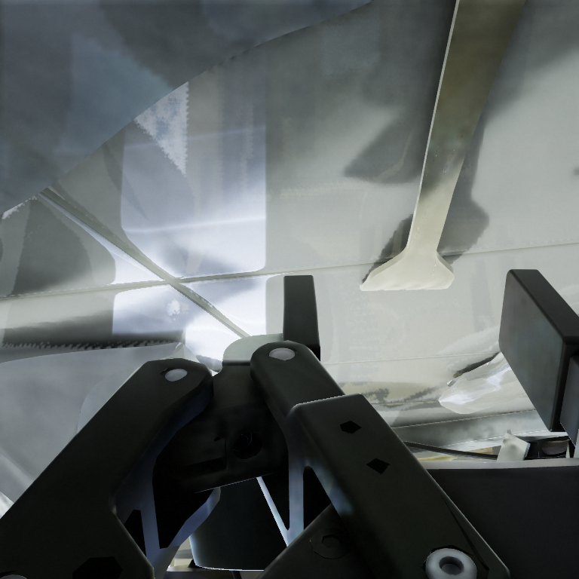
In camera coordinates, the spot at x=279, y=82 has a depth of 13 centimetres.
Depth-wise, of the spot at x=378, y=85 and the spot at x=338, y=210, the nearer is the spot at x=378, y=85.
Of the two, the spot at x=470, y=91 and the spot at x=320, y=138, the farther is the spot at x=320, y=138.
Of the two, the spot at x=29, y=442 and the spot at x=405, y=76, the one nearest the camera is the spot at x=405, y=76.
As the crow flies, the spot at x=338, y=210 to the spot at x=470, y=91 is 6 centimetres.
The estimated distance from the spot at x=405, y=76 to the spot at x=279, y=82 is 2 centimetres.
